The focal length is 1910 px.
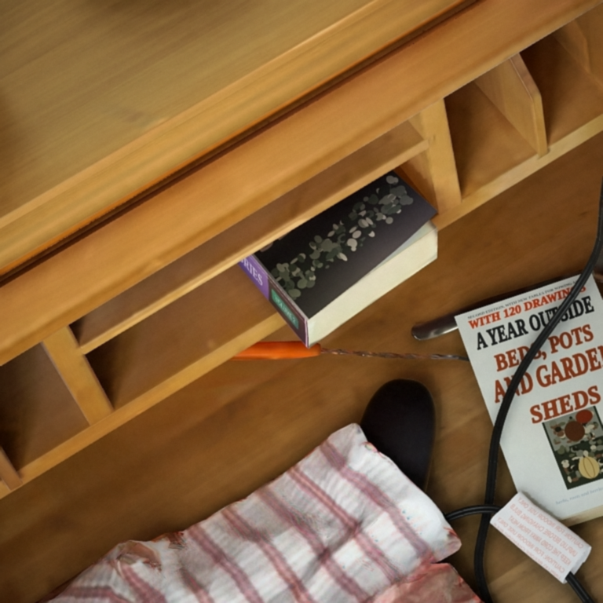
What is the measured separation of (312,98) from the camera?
3.501 ft

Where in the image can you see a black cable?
(517, 528)

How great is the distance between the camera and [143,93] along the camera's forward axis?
1042mm

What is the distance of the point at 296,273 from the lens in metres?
1.244

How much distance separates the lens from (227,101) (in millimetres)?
1034

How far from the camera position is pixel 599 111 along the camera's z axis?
4.275 feet

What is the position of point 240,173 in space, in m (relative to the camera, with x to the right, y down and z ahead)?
(-0.034, -0.071, 1.063)

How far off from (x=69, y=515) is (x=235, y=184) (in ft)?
1.381

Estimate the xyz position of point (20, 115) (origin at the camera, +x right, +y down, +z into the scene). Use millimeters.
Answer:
(-154, -102, 1048)

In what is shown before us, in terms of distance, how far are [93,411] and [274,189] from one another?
0.797 ft

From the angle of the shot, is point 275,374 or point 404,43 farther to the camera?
point 275,374

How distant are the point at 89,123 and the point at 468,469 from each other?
450mm

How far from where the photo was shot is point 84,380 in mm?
1204

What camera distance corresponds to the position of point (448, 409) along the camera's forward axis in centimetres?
138.4

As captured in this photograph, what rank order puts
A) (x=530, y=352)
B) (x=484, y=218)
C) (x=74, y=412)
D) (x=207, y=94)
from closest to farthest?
1. (x=207, y=94)
2. (x=74, y=412)
3. (x=530, y=352)
4. (x=484, y=218)

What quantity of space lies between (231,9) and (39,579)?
499mm

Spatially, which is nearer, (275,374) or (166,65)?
(166,65)

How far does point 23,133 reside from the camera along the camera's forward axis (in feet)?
3.416
